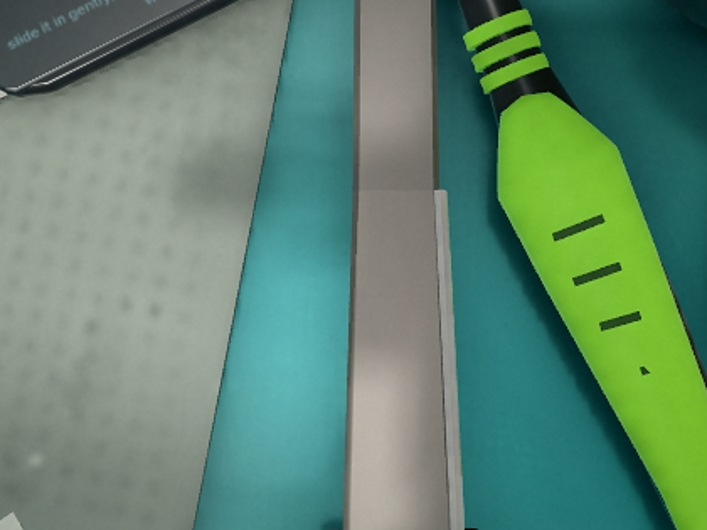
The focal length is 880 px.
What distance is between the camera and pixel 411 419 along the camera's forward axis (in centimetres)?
9.5

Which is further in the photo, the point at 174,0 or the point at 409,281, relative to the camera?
the point at 174,0

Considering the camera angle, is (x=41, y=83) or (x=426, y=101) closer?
(x=426, y=101)

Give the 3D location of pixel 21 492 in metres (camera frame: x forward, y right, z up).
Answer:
(0.127, -0.048, -0.033)

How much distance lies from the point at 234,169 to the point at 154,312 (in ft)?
0.078

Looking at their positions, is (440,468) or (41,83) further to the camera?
(41,83)

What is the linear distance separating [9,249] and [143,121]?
2.7 cm

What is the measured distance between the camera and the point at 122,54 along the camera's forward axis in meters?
0.124

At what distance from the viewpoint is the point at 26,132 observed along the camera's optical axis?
0.416ft

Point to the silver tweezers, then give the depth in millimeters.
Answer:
(408,310), 98 millimeters

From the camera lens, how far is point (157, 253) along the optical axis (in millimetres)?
127

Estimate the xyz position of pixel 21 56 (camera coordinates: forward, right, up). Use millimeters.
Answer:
(123, -47, 29)

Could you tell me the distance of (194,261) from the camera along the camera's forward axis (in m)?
0.127

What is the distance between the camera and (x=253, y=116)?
0.126 m

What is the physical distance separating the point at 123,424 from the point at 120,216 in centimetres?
3.0

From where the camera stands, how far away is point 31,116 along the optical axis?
0.127 metres

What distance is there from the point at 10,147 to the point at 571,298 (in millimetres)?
82

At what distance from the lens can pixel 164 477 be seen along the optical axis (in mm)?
127
